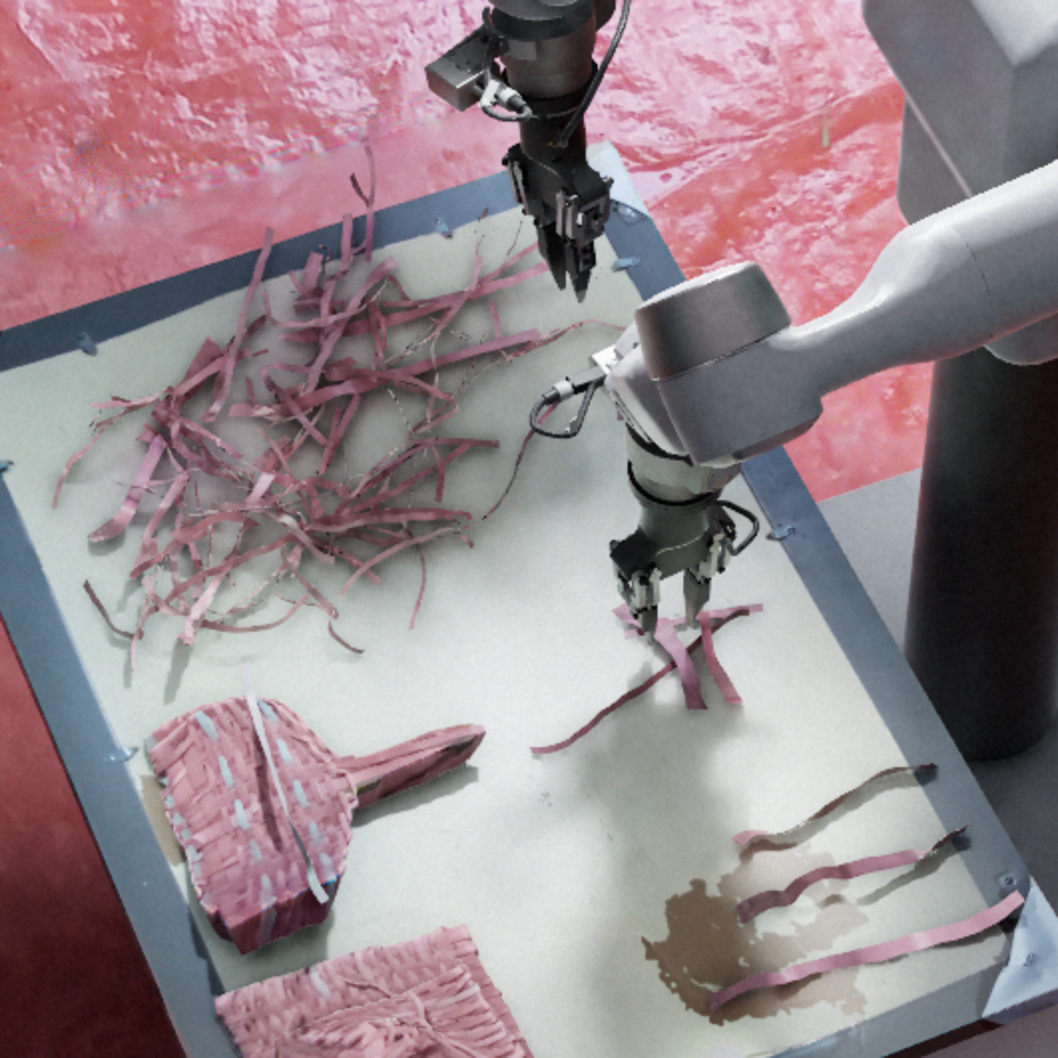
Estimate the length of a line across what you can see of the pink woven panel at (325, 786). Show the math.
True size ≈ 23.3 cm
Endpoints: (182, 846), (482, 723)
Apparent size = √((482 − 182)² + (846 − 723)²) = 324 px
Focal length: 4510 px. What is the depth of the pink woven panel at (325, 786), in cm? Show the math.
Depth = focal length × true size ÷ apparent size = 4510 × 23.3 ÷ 324 = 324.3 cm
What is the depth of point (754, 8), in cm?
449.2
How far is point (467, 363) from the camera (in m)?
3.54
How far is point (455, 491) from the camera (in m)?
3.46
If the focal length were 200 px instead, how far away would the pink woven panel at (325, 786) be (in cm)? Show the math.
Depth = focal length × true size ÷ apparent size = 200 × 23.3 ÷ 324 = 14.4 cm
